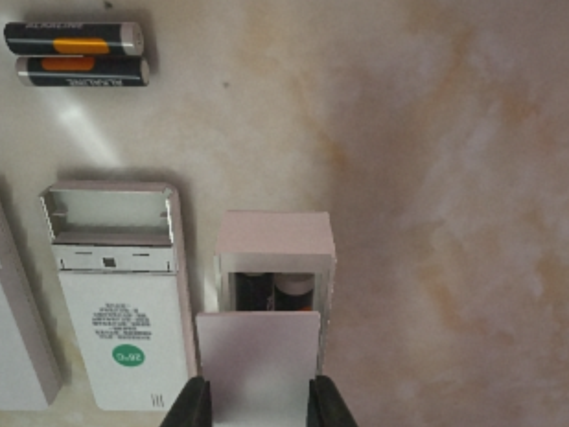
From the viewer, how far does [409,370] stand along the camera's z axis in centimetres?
22.8

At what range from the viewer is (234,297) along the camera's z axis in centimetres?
10.4

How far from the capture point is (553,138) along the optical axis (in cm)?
16.1

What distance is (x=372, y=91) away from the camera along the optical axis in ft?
0.497

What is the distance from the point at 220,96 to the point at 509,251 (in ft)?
0.490

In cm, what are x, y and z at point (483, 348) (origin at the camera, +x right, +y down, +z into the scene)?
(11.0, 7.4, 22.0)

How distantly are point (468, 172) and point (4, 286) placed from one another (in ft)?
0.684

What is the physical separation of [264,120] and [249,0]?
0.138 ft

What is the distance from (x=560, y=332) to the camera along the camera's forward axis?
214mm

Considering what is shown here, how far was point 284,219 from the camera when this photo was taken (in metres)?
0.103

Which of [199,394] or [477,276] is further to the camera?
[477,276]

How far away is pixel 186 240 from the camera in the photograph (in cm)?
18.4

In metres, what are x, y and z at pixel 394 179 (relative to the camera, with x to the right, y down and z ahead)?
(0.047, -0.015, 0.170)

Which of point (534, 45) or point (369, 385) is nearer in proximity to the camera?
point (534, 45)

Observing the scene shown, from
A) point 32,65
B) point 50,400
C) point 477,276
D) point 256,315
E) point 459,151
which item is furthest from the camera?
point 50,400

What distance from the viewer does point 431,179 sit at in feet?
0.557

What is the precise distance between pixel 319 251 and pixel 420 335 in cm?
15.1

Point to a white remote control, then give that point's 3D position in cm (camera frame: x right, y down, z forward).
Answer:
(115, 315), at (-7.8, 4.7, 18.3)
